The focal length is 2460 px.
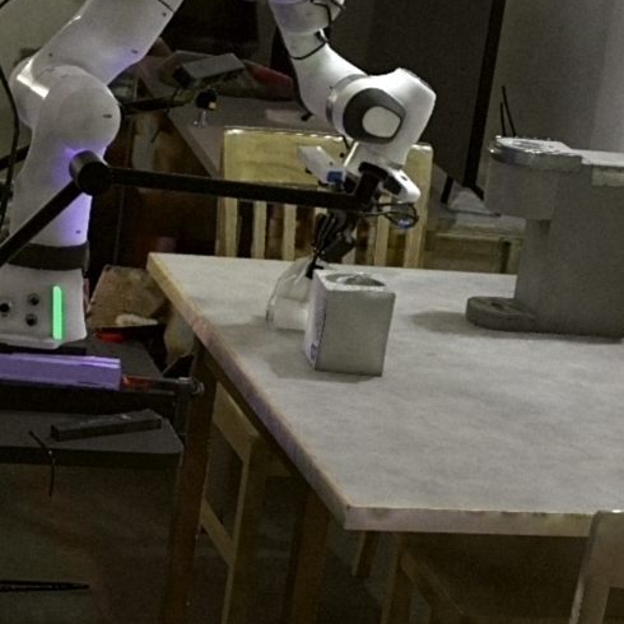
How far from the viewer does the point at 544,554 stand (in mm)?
3964

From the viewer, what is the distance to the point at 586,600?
2.885 meters

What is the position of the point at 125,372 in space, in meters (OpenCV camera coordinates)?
(-0.269, 0.087, 3.549)

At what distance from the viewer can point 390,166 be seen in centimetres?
384.0

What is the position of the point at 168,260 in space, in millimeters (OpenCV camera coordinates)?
(-245, -88, 4216)

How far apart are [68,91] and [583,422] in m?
0.911

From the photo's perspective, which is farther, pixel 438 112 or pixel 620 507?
pixel 438 112

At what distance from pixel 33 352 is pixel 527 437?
714 millimetres

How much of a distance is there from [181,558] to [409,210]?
1003mm

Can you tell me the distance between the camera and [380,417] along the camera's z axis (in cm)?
352.6

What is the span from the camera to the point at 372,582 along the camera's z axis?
4975mm

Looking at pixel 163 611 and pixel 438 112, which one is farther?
pixel 438 112

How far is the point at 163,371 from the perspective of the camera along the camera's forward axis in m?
3.657

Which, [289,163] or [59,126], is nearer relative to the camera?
[59,126]

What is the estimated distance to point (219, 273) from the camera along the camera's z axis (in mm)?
4181

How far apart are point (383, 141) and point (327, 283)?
25.6cm

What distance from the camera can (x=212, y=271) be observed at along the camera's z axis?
4182 mm
